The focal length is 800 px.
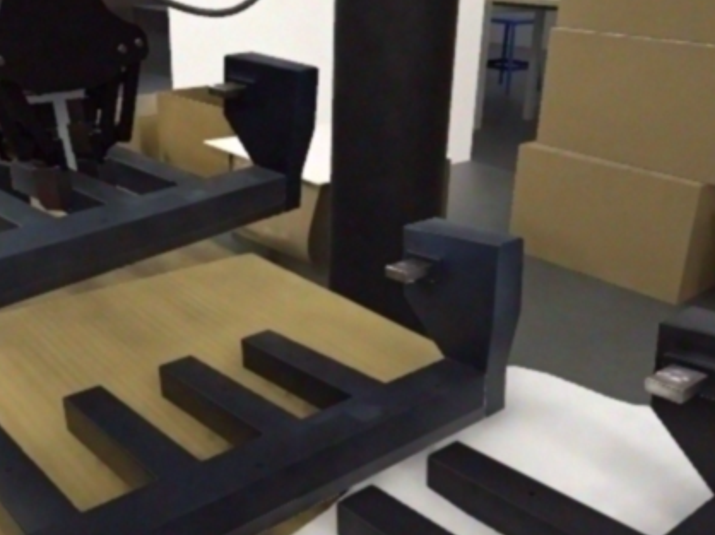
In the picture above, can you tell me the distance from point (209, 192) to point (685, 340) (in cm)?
21.3

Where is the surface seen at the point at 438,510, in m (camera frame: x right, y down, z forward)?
(0.027, 0.082, 0.266)

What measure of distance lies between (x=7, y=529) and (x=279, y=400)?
0.121m

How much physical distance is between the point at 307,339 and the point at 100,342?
98mm

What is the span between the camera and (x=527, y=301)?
2.129 meters

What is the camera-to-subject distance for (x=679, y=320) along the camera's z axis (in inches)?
9.88

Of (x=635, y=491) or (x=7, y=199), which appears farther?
(x=7, y=199)

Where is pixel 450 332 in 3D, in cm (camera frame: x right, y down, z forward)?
(3.8, 2.6, 32.2)

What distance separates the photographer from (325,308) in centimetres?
41.6

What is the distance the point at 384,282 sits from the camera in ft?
2.897

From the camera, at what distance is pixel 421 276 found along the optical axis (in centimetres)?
31.5

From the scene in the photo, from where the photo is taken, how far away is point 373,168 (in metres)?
0.837

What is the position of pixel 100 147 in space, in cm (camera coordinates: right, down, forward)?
(-11.8, -5.5, 36.4)

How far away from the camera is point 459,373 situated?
1.022 ft

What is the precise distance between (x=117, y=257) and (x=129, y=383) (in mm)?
55

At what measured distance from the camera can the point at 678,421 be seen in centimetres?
25.4

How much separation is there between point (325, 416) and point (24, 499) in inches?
3.98

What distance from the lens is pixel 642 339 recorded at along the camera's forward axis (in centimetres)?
194.4

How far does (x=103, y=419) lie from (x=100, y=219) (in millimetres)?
86
